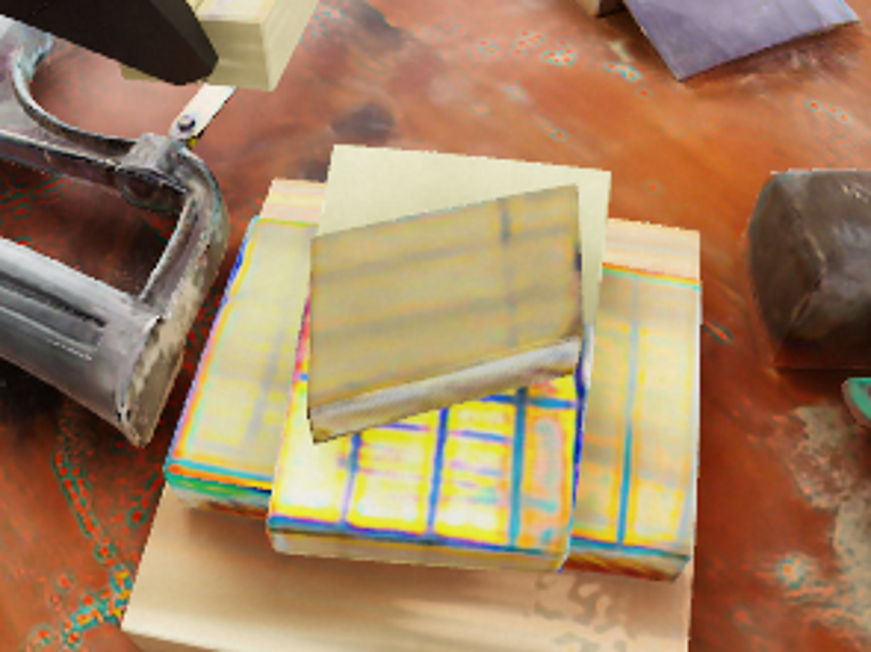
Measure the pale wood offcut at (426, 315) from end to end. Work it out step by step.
Physical span: about 5.5 cm
Edges: (310, 341), (581, 282)
Apparent span = sqrt((581 - 310)^2 + (341 - 282)^2) = 277 px
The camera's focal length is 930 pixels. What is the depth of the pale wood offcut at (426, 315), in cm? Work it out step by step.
Depth = focal length * physical span / apparent span = 930 * 5.5 / 277 = 18.5 cm
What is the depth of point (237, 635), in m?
0.19
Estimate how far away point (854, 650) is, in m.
0.21
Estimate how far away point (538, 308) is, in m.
0.18
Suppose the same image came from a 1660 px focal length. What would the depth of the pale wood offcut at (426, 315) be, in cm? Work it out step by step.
Depth = focal length * physical span / apparent span = 1660 * 5.5 / 277 = 33.0 cm
